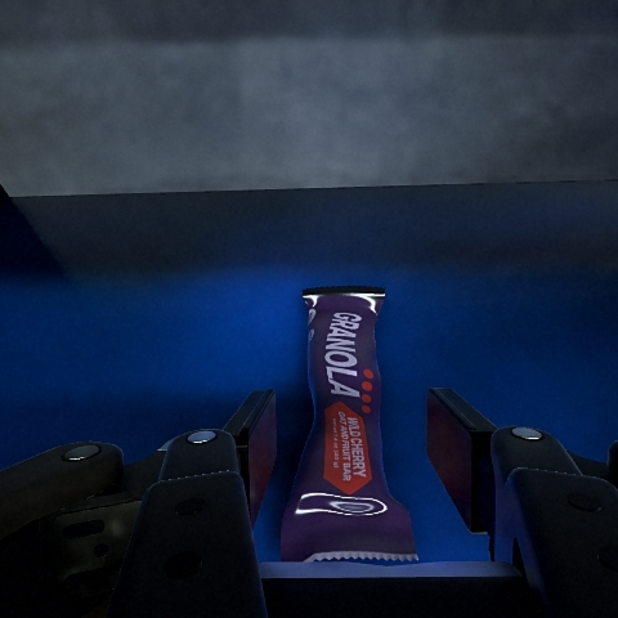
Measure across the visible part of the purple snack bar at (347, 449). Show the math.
Actual span: about 13.9 cm
Opposite edges: (346, 285), (349, 557)
Span in pixels = sqrt((349 - 346)^2 + (557 - 285)^2) = 272 px
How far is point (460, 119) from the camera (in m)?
0.309
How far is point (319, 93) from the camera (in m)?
0.292
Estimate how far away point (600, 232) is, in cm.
29.7
